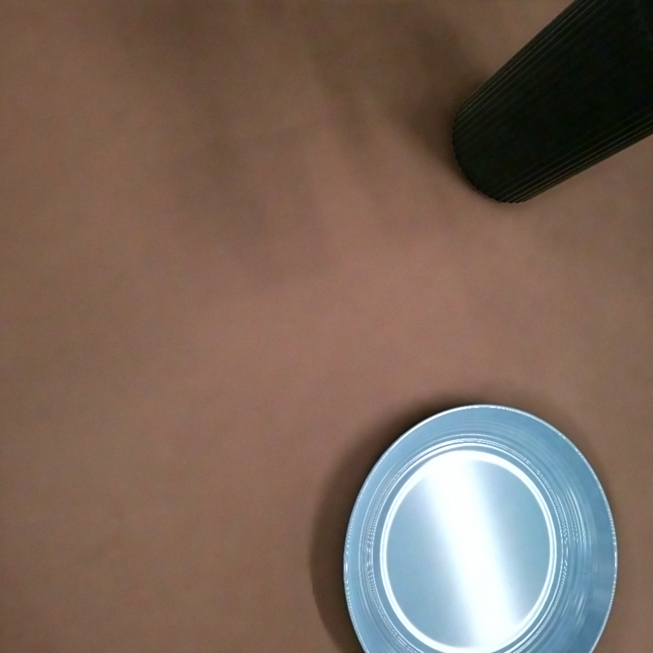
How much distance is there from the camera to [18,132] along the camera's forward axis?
0.42 meters

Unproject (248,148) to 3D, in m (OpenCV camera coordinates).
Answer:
(-0.053, -0.120, 0.458)

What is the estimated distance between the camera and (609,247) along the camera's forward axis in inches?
21.01

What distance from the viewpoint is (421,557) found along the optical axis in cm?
45.3

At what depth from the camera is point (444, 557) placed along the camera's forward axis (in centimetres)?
45.7

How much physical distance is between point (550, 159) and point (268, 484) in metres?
0.27

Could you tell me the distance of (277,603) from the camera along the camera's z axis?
42.5 centimetres

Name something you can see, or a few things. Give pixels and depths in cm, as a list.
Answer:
- blue plate (521, 521): 47.8 cm

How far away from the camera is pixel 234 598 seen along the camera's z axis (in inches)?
16.46

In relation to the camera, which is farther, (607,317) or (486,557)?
(607,317)

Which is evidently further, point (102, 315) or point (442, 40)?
point (442, 40)

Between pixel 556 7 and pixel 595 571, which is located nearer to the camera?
pixel 595 571

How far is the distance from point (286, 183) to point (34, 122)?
161mm

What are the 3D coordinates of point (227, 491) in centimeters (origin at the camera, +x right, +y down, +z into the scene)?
(-6.2, 10.3, 42.5)

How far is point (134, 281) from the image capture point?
0.42 m

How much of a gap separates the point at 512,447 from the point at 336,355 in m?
0.14

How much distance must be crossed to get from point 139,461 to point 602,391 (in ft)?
1.11

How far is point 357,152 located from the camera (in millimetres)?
481
